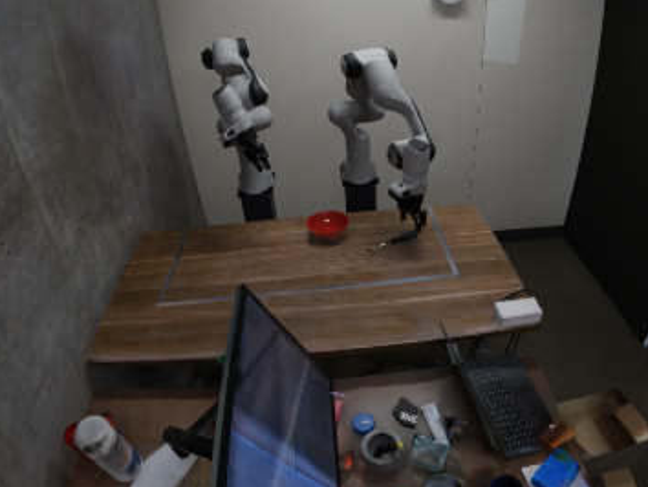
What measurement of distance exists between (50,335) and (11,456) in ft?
1.265

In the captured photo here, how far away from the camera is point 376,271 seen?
1.453 m

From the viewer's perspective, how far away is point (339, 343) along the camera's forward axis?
1.203m

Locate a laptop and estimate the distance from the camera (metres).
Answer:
(513, 434), 0.989 metres

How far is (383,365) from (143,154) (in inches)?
63.72

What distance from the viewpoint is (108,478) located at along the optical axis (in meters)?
0.981

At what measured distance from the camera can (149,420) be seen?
1149 mm

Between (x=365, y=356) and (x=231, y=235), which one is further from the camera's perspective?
(x=365, y=356)

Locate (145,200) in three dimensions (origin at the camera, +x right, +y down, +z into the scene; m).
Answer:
(-0.828, -0.202, 1.852)

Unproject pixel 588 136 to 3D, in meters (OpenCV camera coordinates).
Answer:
(1.763, -0.744, 2.417)

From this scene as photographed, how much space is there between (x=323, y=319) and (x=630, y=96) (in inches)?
85.15

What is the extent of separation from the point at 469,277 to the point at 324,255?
52.4cm

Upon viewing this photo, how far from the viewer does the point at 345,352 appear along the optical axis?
1.190 meters

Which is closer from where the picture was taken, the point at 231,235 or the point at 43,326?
the point at 43,326

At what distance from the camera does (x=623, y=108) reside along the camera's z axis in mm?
1997

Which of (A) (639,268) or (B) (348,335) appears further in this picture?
(A) (639,268)

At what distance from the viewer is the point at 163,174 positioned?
2.086 meters

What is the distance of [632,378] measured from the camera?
186.2 cm
